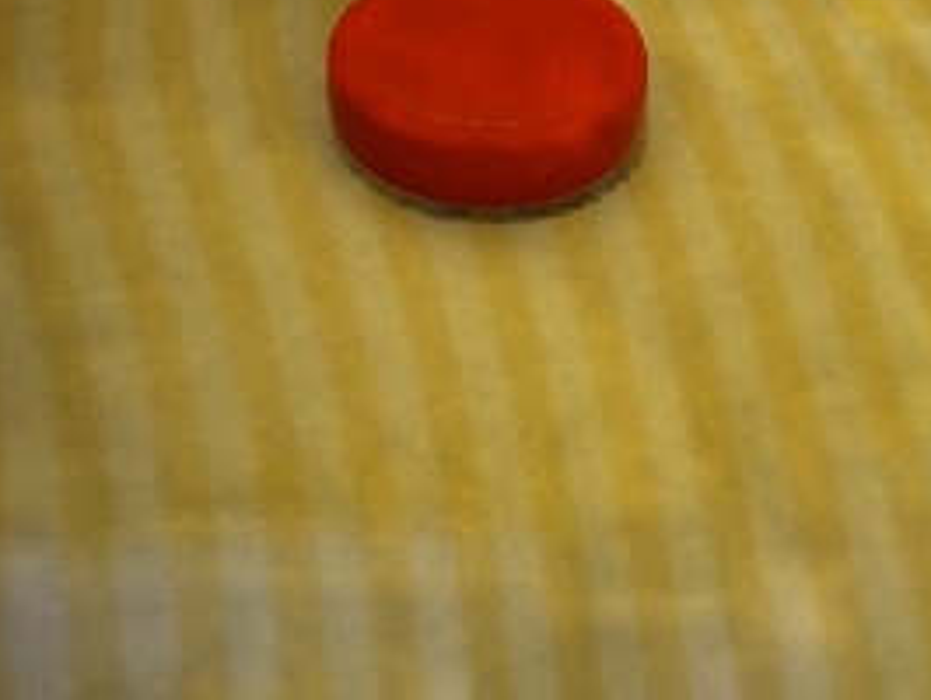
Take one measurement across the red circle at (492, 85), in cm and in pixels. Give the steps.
Actual span ~ 3.1 cm
Edge pixels: (326, 85), (647, 85)
Span in pixels = 647 - 326 = 321 px
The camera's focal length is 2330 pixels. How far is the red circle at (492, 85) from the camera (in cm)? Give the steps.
Distance = focal length * actual span / span in pixels = 2330 * 3.1 / 321 = 22.5 cm
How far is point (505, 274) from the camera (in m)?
0.220
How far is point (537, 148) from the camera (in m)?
0.222
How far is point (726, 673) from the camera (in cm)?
19.0
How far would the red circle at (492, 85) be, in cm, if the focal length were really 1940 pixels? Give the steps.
Distance = focal length * actual span / span in pixels = 1940 * 3.1 / 321 = 18.7 cm
